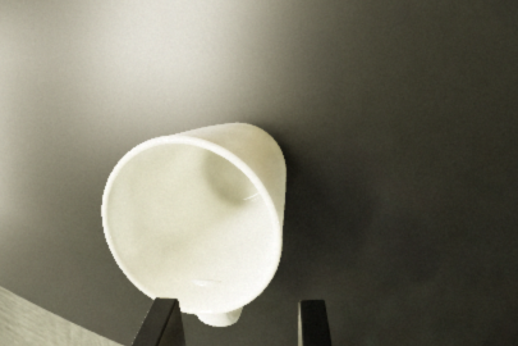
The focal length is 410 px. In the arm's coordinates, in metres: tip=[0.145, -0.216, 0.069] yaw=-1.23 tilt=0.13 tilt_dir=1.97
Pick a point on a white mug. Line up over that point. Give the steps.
White mug: at (202, 208)
Going straight down, the gripper lands at: (274, 226)
Offset right in the picture ~ -0.056 m
Offset up in the picture ~ -0.020 m, after correcting for the viewing angle (in raw pixels, the point is above the landing spot)
Picture right, in the arm's axes = (cos(yaw), sin(yaw)) = (cos(-1.23), sin(-1.23)) = (0.334, -0.942)
Picture up, in the arm's axes = (-sin(yaw), cos(yaw)) = (0.942, 0.334)
Move = offset right * picture right + offset up * picture up = -0.056 * (0.334, -0.942) + (-0.020) * (0.942, 0.334) = (-0.038, 0.046) m
Goal = tip + move = (0.145, -0.216) + (-0.038, 0.046) = (0.107, -0.170) m
Distance to move = sqrt((-0.038)**2 + 0.046**2) = 0.060 m
Lined up to begin with (within 0.02 m)? 0.060 >= 0.02, so no
